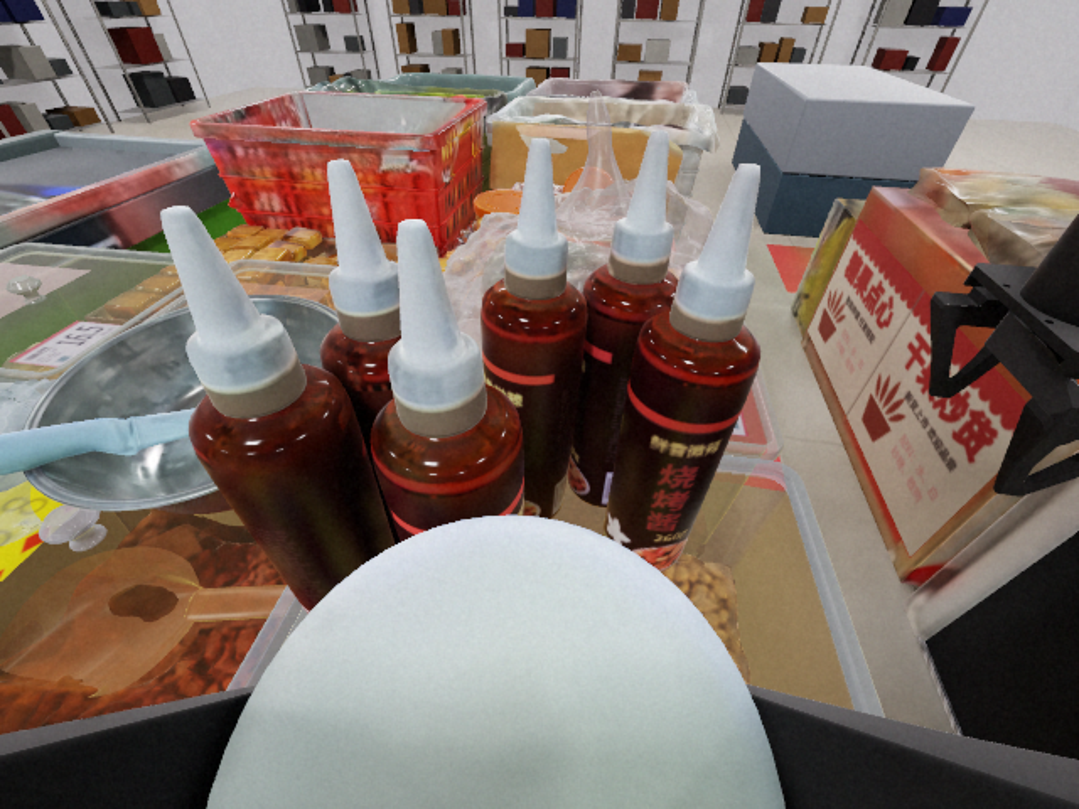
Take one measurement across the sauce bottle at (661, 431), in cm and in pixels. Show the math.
True size ≈ 4.9 cm
Opposite edges: (622, 416), (723, 456)
Size in pixels = √((723 - 622)² + (456 - 416)²) = 109 px
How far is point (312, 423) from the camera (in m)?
0.150
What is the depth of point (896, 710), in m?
1.068
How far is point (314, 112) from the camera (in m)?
1.025
